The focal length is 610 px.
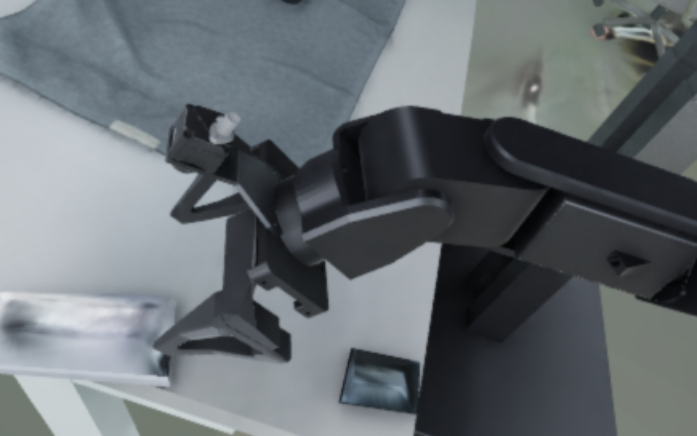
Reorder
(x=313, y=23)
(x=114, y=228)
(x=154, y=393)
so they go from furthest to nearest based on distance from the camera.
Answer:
(x=313, y=23)
(x=114, y=228)
(x=154, y=393)

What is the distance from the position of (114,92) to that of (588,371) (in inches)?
42.10

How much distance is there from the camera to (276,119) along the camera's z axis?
653 mm

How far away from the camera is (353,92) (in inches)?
28.52

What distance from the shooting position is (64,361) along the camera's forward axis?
0.425m

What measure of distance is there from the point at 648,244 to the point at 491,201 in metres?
0.104

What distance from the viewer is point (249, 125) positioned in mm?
634

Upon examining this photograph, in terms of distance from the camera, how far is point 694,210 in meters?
0.354

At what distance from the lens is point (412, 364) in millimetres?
518

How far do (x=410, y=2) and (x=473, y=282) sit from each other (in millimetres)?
602

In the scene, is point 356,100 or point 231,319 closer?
point 231,319

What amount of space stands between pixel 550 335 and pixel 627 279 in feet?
3.108

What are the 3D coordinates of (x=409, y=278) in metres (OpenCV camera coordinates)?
(0.059, 0.057, 0.588)

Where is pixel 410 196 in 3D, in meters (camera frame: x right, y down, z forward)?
(0.034, -0.012, 0.329)

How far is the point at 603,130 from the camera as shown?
95.2cm

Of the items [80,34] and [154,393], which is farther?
[80,34]

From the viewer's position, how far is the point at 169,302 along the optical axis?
47.3 centimetres

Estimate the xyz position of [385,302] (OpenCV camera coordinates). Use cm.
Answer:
(3.4, 7.6, 56.2)

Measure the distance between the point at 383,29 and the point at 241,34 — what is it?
0.207m

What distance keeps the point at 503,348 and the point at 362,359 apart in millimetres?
788

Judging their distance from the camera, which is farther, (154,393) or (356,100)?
(356,100)

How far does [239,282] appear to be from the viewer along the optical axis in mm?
346

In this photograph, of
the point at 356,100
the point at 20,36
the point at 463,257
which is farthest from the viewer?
the point at 463,257
